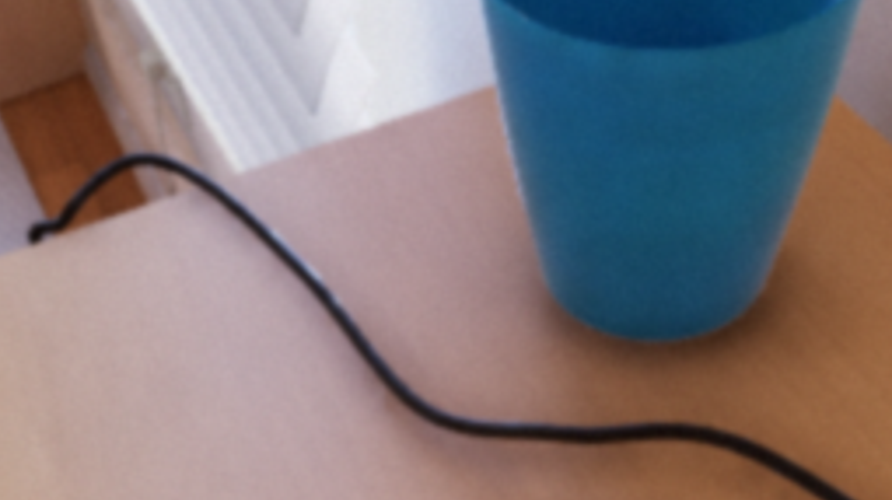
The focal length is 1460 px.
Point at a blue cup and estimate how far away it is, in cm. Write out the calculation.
Position in the image: (697, 162)
Edge pixels: (486, 30), (821, 131)
Apparent span = sqrt((821 - 486)^2 + (131 - 30)^2) = 350 px
Actual span: about 6.8 cm
Distance from the camera = focal length * actual span / apparent span = 1460 * 6.8 / 350 = 28.4 cm
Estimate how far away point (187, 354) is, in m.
0.340
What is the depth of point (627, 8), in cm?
32.8
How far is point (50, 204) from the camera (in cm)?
163.9
